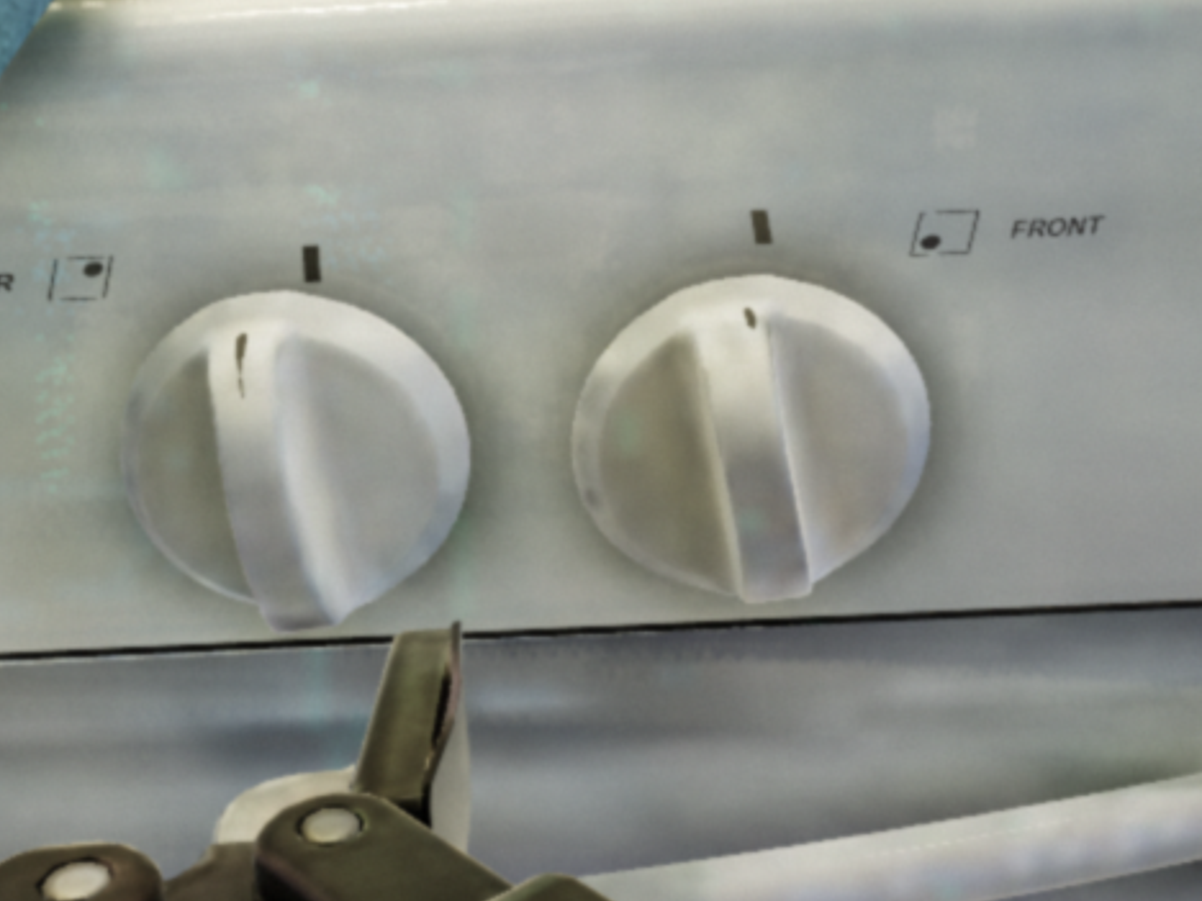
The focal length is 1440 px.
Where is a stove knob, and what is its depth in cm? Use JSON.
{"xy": [728, 386], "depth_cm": 21.5}
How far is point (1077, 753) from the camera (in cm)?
28.5
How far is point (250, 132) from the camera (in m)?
0.232
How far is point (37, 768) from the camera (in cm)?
28.6
